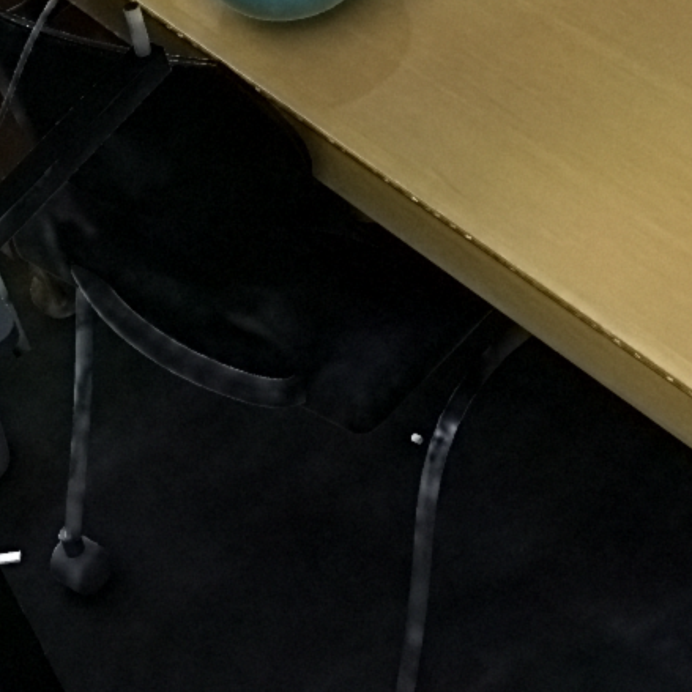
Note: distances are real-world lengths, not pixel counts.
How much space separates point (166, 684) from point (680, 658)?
525 millimetres

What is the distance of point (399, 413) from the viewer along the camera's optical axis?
126.68 inches

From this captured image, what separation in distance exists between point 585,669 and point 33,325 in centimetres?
83.7

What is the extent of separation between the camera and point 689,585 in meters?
2.988

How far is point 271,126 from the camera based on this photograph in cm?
234.2

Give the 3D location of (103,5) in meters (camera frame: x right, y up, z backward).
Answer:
(-0.213, 0.298, -2.575)

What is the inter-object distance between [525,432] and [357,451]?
184 millimetres

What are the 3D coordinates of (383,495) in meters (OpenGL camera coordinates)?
(0.040, -0.159, -3.144)

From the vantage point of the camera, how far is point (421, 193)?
2.284 meters

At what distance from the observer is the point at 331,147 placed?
2355 mm

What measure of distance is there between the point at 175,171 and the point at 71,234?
39.0 centimetres

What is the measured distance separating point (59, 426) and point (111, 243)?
551 mm

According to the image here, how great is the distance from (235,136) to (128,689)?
33.54 inches

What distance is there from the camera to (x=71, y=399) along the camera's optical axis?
3.325 meters

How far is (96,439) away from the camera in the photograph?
327.7cm

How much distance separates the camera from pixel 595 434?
314.6 centimetres

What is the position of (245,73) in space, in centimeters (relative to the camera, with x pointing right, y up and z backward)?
(-8.3, 22.4, -241.8)

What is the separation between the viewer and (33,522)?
321.2 centimetres
